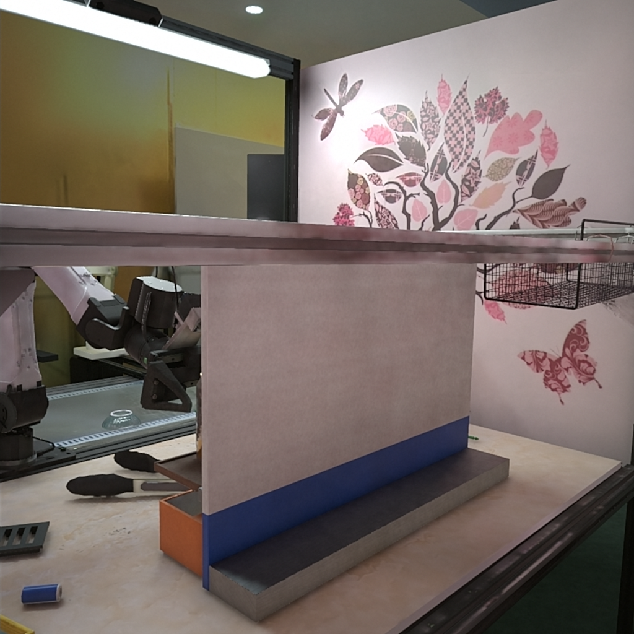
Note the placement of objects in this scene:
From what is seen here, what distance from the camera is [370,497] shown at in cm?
90.8

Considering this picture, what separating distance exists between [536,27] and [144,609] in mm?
1313

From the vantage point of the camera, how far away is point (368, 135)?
1.641 m

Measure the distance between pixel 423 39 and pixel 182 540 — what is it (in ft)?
4.228

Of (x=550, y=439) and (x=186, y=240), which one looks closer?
(x=186, y=240)

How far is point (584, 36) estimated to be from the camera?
1232 millimetres

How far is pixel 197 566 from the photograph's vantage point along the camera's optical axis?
0.744m

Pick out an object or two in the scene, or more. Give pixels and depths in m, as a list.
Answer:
- black wire basket (577,299): 0.901 m
- long grey block (364,467): 0.911 m
- small blue cylinder (32,597): 0.681 m
- grating (15,532): 0.826 m
- glass dish (120,421): 1.308 m

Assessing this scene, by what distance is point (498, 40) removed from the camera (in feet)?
4.464

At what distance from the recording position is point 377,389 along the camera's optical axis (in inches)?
36.11

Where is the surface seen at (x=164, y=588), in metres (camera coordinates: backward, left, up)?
(-0.721, 0.182, -0.323)

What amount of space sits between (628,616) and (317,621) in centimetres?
88.8

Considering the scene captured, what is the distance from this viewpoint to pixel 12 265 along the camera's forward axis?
29.2 cm

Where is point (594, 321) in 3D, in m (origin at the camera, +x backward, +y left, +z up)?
(-1.264, -0.579, -0.010)

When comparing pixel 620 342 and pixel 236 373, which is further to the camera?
pixel 620 342

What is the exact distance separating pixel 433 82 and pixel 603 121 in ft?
1.429

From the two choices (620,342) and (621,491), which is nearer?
(621,491)

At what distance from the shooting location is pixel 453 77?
144.6cm
